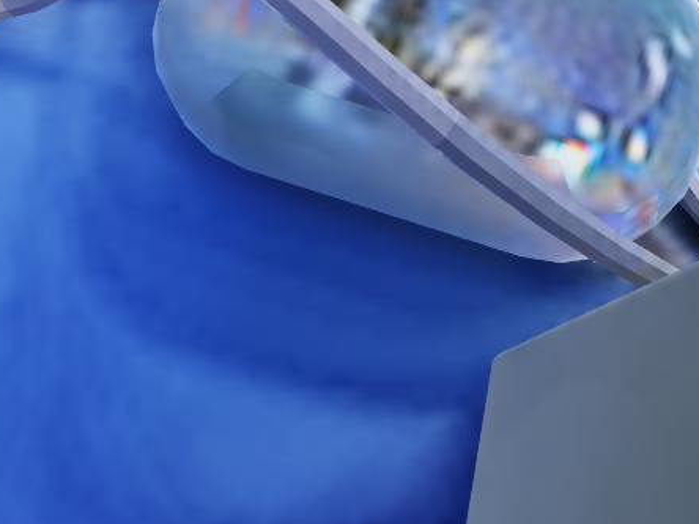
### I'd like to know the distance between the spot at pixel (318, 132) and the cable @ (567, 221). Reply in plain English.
The cable @ (567, 221) lies at a distance from the spot at pixel (318, 132) of about 4.3 centimeters.

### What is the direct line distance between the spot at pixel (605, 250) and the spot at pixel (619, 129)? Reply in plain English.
The actual distance between the spot at pixel (605, 250) and the spot at pixel (619, 129) is close to 2.2 centimeters.

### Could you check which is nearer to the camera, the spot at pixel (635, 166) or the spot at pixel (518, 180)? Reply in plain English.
In this photo, of the spot at pixel (635, 166) and the spot at pixel (518, 180), the one closer to the camera is the spot at pixel (518, 180).

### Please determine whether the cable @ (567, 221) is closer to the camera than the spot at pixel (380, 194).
Yes.

